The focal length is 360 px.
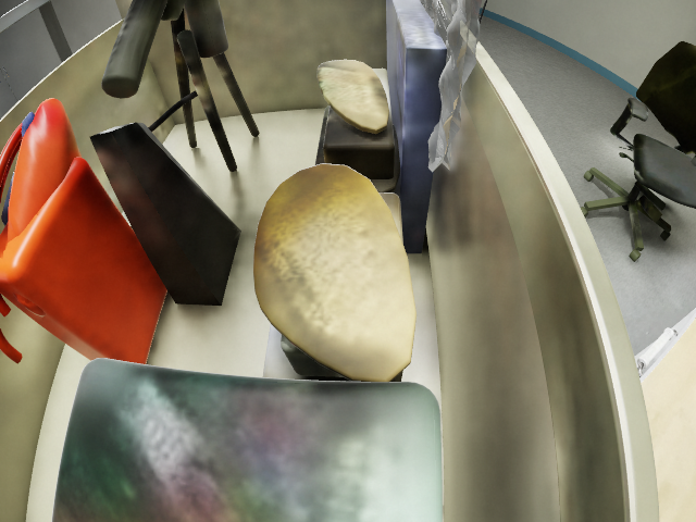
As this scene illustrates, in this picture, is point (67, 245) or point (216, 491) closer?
point (216, 491)

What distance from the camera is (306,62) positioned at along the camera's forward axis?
367 mm

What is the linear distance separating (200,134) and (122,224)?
0.807 feet

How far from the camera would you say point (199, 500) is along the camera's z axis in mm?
80

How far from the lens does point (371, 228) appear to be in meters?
0.137

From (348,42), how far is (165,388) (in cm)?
37.8

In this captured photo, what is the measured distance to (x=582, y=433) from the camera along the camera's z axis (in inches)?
2.16

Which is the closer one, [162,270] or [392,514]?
[392,514]

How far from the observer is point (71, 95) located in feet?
0.777

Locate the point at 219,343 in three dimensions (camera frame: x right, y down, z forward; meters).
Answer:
(-0.093, 0.059, 0.243)

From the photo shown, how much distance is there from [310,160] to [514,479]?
33.0 cm

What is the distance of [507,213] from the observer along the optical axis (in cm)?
10.5

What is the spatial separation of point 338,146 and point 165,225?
10.9 centimetres

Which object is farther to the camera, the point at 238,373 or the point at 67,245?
the point at 238,373

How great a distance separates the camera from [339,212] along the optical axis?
0.143 m

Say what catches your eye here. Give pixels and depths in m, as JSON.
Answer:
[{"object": "black angular container", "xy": [208, 248], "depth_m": 0.241}, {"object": "office chair", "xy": [674, 178], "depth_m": 1.110}, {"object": "small black tripod", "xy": [117, 76], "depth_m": 0.110}]

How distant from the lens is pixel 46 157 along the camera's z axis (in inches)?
5.58

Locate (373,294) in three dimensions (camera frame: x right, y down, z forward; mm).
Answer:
(9, 11, 121)
